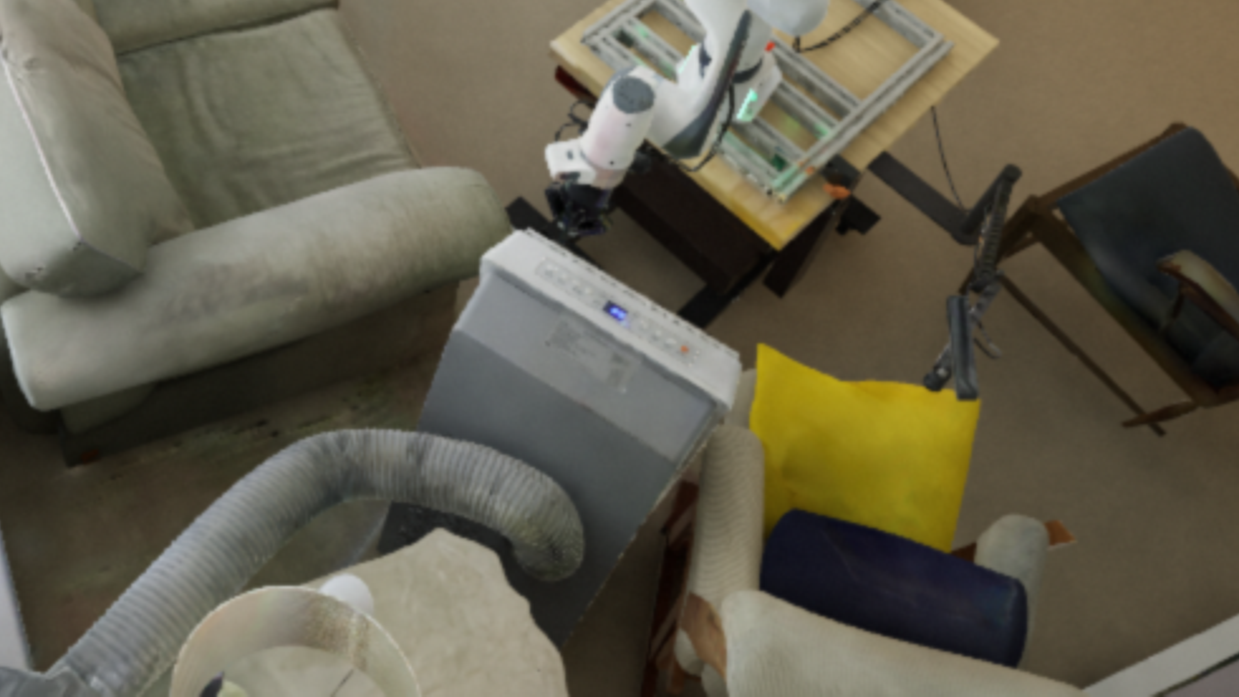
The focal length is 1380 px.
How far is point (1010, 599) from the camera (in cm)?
226.8
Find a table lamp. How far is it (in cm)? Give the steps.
Pixel: (331, 632)
Endpoints: (186, 641), (396, 641)
Apparent size = 396 - 186 = 210 px
Real size ≈ 25.4 cm
Depth = focal length · real size / apparent size = 1380 · 25.4 / 210 = 166.9 cm
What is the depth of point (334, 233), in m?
2.547
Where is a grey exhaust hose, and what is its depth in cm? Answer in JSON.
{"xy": [546, 541], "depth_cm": 237.3}
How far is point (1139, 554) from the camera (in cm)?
317.1
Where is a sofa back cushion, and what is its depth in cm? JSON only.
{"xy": [89, 218], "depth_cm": 230.9}
